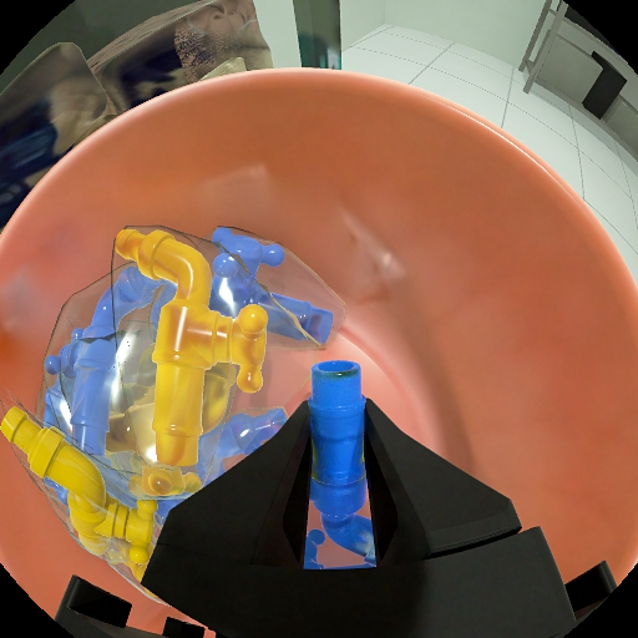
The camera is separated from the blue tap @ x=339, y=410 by 3.6 inches.
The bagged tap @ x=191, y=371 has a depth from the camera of 3.6 inches.
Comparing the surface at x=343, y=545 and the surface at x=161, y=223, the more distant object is the surface at x=161, y=223.
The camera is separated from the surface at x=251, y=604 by 1.0 inches.
